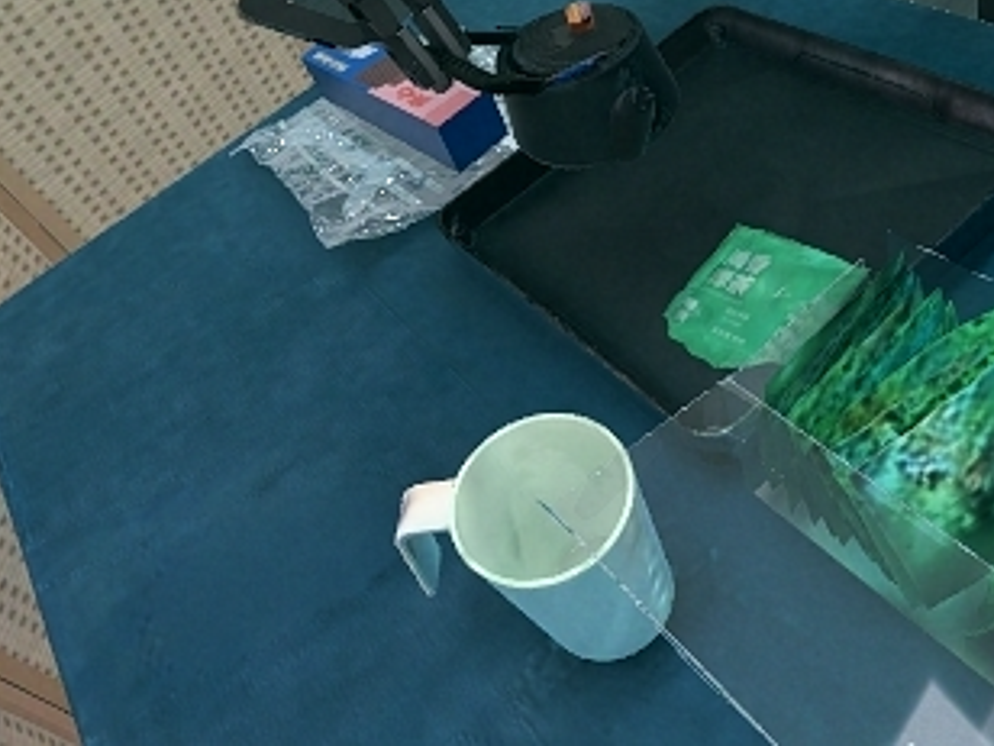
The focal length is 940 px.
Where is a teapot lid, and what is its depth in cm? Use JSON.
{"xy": [569, 27], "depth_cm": 49.6}
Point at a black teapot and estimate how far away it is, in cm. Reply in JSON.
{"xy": [637, 98], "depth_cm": 45.9}
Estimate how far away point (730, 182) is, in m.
0.61
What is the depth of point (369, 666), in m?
0.47
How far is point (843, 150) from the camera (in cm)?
59.3
